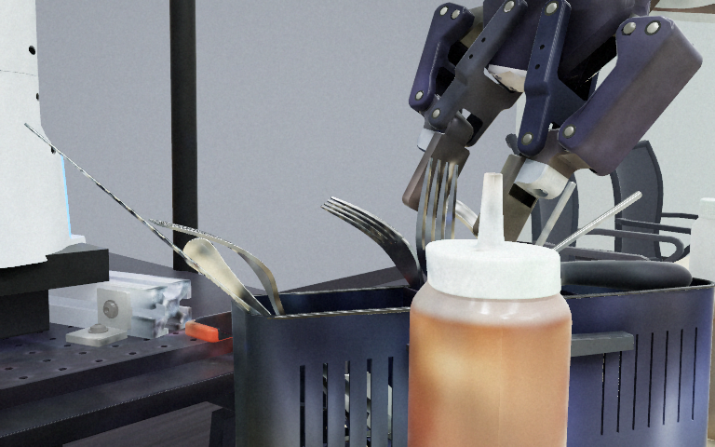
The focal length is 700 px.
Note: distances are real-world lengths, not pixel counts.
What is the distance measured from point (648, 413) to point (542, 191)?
0.154 meters

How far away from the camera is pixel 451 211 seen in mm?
302

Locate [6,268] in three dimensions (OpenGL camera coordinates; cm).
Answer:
(-25.4, -3.3, -50.8)

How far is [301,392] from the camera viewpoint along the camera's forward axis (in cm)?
35.3

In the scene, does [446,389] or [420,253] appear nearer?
[446,389]

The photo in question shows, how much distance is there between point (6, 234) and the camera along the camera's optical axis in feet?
1.644

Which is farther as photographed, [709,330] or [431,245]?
[709,330]

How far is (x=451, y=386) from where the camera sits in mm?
197

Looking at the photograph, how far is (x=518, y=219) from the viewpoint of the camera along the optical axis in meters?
0.297

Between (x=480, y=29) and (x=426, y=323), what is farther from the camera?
(x=480, y=29)

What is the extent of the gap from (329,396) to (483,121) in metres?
0.147

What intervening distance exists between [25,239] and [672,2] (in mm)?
451

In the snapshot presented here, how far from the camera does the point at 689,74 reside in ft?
0.877

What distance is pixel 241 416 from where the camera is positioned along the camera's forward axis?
1.036 ft

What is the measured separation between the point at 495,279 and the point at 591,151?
10.1cm

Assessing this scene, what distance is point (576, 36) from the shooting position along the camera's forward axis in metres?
0.288

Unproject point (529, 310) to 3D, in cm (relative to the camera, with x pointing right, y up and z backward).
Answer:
(4.7, -2.4, -19.4)

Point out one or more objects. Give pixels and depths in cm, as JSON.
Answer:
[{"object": "metal rod", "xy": [554, 214], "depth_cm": 38.6}, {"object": "fork", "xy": [424, 237], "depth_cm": 31.8}]
